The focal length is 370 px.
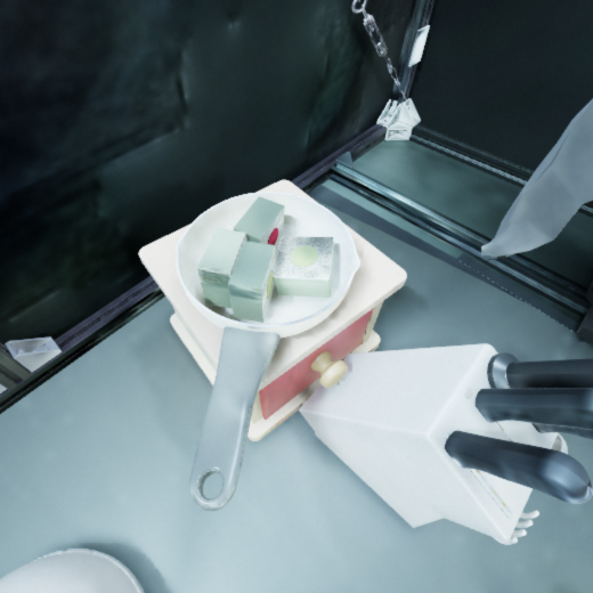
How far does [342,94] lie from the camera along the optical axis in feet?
1.529

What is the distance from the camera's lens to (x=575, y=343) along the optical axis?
37.2 centimetres

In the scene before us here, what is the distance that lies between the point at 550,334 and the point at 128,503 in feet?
1.328

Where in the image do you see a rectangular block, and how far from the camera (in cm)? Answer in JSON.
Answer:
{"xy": [216, 286], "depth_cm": 22.5}

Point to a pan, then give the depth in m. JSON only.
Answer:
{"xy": [214, 441], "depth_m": 0.168}

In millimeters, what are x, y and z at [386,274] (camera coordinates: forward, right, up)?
(272, 64, 17)

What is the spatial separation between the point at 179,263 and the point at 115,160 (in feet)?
0.404

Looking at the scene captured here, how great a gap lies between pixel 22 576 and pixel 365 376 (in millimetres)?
240

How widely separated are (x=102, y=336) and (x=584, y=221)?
0.578 metres

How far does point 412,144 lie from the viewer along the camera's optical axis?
0.571m

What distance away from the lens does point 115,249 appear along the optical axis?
33.4 cm

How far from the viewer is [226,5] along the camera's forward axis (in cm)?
27.9

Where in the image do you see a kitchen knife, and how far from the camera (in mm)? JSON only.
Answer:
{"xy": [585, 406], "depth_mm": 155}

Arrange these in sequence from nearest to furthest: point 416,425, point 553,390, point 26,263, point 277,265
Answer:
point 553,390
point 416,425
point 277,265
point 26,263

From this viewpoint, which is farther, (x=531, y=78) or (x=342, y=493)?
(x=531, y=78)

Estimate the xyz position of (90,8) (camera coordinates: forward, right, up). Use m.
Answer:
(0.213, -0.129, 0.181)

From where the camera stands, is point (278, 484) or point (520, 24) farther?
point (520, 24)

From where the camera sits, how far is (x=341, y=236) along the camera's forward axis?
26.1cm

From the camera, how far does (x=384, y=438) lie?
8.42 inches

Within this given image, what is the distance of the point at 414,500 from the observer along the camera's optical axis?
0.781 feet
